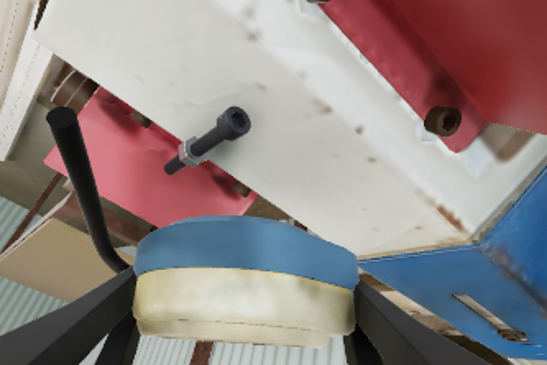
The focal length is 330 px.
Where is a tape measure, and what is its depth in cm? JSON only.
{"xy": [196, 278], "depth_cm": 7.7}
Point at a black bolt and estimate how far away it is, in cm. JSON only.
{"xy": [225, 125], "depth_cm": 10.2}
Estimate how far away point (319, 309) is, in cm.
8.1
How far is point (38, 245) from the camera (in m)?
1.206
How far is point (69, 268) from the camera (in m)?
1.388
